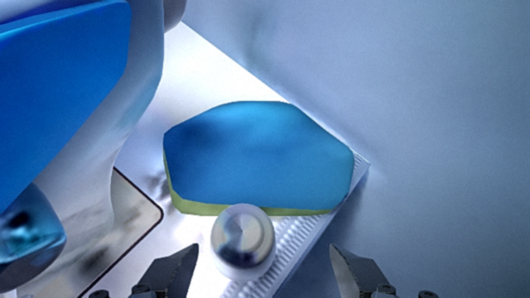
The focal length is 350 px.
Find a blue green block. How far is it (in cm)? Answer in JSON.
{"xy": [228, 168], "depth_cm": 31.5}
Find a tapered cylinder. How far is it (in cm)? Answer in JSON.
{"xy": [240, 255], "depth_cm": 23.6}
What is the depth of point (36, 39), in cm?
13.0
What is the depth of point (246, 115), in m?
0.359
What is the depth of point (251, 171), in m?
0.321
